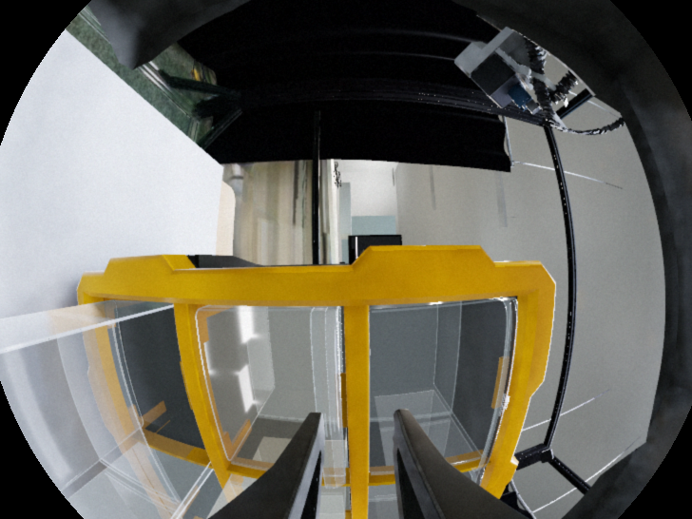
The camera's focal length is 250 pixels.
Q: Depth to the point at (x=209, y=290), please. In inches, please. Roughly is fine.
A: Approximately 4 inches.
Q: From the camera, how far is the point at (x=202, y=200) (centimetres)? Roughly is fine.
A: Approximately 32 centimetres.
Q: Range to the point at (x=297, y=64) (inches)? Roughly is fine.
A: The depth is 43 inches.
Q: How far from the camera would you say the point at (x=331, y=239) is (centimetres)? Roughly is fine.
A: The depth is 146 centimetres.
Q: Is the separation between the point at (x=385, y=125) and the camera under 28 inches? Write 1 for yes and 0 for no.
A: 0
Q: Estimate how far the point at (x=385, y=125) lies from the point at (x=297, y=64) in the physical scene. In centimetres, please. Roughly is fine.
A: Best guess: 61 centimetres.
